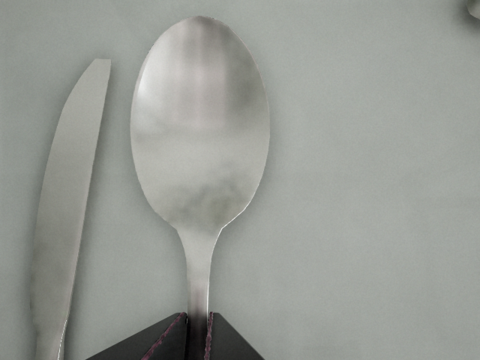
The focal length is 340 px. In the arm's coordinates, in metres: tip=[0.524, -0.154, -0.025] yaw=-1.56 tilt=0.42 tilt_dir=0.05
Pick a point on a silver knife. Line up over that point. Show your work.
Silver knife: pixel (80, 120)
Going straight down, the gripper lands at: (212, 316)
Gap right in the image ~ -0.055 m
Gap up in the image ~ 0.075 m
Image right, in the arm's axes = (cos(yaw), sin(yaw)) = (cos(-1.56), sin(-1.56)) = (0.011, -1.000)
Image up, in the arm's axes = (-sin(yaw), cos(yaw)) = (1.000, 0.011)
Move = gap right * image right + gap up * image up = -0.055 * (0.011, -1.000) + 0.075 * (1.000, 0.011) = (0.074, 0.056) m
Goal = tip + move = (0.524, -0.154) + (0.074, 0.056) = (0.598, -0.098) m
Length of the move = sqrt(0.074**2 + 0.056**2) = 0.093 m
Lined up already (within 0.02 m)? 0.093 >= 0.02, so no
